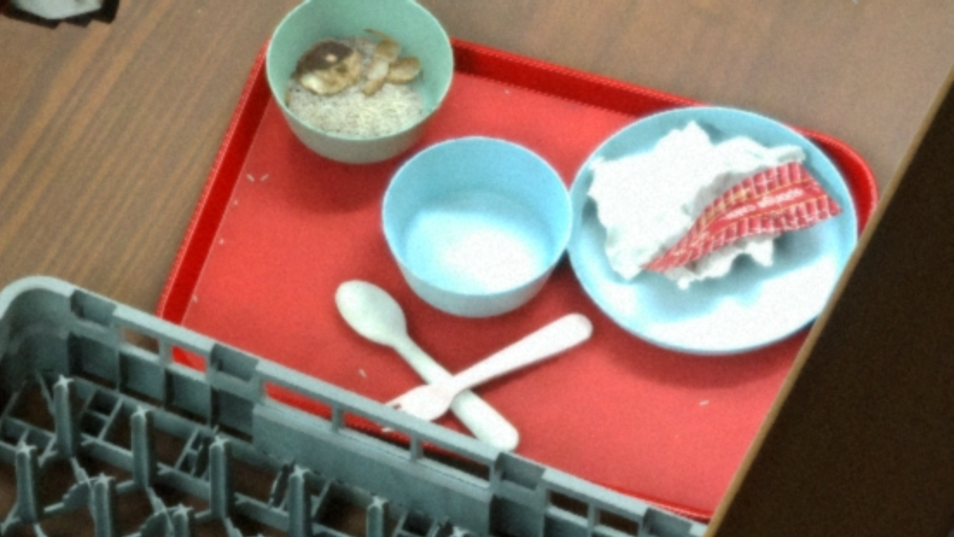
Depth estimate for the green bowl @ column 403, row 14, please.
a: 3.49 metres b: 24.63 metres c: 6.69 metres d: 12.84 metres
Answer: a
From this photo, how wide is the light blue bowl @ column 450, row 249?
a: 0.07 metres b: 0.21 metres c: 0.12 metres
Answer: c
